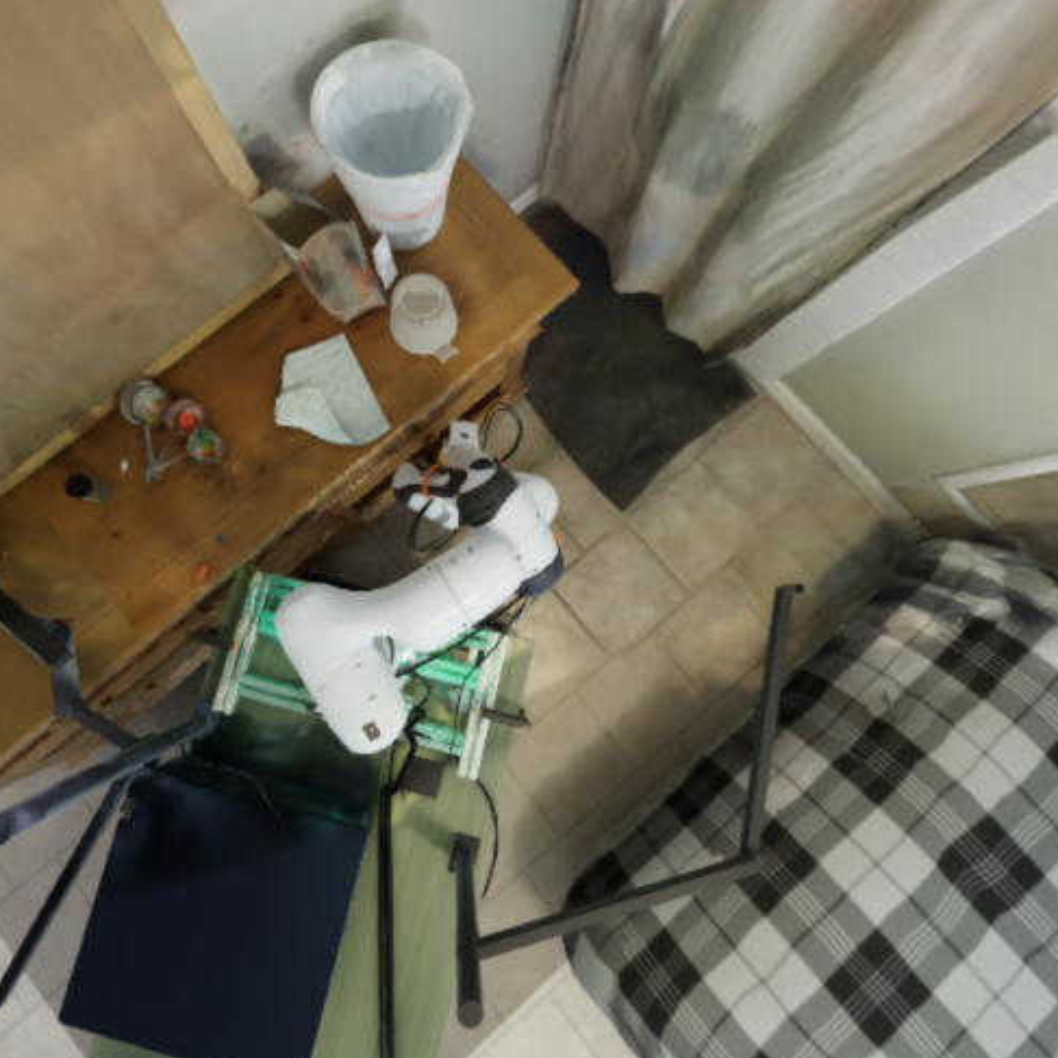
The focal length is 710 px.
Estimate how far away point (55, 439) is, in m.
1.31
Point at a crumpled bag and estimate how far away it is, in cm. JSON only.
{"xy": [348, 274], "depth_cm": 125.3}
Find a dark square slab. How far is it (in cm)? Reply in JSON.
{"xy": [205, 956], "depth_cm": 113.4}
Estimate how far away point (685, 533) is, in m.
2.20
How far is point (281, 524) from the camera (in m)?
1.33
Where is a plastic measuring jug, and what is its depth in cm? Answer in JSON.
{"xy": [416, 298], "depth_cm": 127.5}
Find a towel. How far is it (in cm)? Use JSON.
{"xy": [337, 392], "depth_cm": 136.8}
